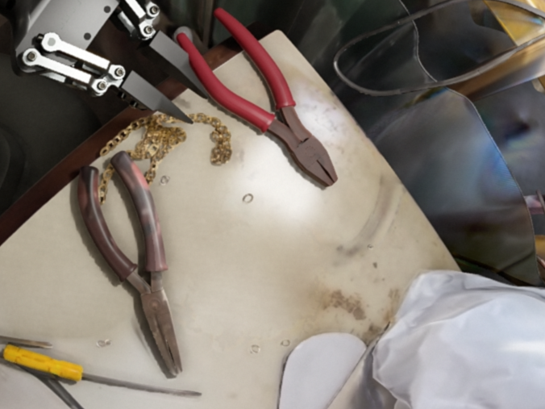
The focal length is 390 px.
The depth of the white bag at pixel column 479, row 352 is 0.171m.
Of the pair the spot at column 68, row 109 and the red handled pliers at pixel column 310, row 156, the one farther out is the spot at column 68, row 109.
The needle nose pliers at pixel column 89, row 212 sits 0.248m from the camera.
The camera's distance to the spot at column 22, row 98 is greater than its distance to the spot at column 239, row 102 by 0.391m.
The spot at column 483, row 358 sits 0.168m from the camera.
